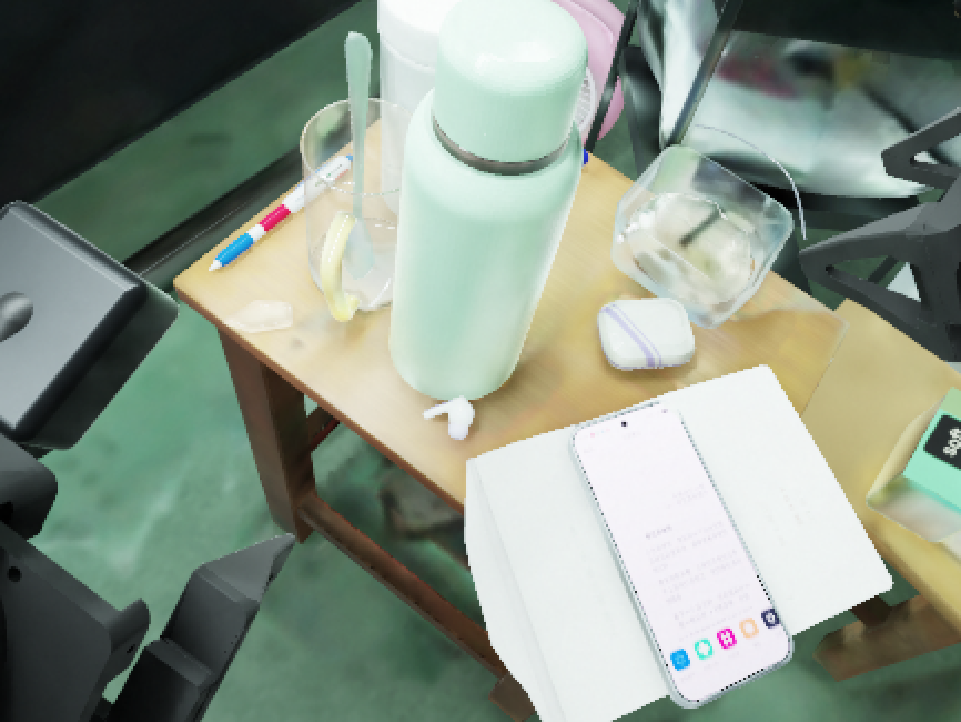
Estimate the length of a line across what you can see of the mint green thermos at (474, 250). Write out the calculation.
True size: about 7.7 cm
Edges: (397, 237), (550, 264)
Size in the image = sqrt((550 - 397)^2 + (264 - 237)^2) = 155 px
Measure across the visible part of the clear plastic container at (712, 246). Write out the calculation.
True size: about 11.0 cm
Edges: (628, 190), (763, 280)
Size in the image = sqrt((763 - 628)^2 + (280 - 190)^2) = 162 px
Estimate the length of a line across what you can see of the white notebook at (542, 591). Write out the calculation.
True size: about 7.6 cm
Edges: (481, 612), (614, 568)
Size in the image = sqrt((614 - 481)^2 + (612 - 568)^2) = 140 px
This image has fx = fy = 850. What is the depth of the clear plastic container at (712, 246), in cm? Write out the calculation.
Distance from the camera = focal length * true size / size in the image = 850 * 11.0 / 162 = 57.7 cm
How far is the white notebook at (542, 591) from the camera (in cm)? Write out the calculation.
Distance from the camera = focal length * true size / size in the image = 850 * 7.6 / 140 = 46.1 cm
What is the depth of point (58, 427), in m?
0.19
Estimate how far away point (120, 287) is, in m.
0.19
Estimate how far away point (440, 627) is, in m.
0.79
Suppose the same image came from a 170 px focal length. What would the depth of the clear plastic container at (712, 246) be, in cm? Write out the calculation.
Distance from the camera = focal length * true size / size in the image = 170 * 11.0 / 162 = 11.5 cm
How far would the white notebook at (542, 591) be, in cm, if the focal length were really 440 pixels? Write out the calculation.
Distance from the camera = focal length * true size / size in the image = 440 * 7.6 / 140 = 23.9 cm
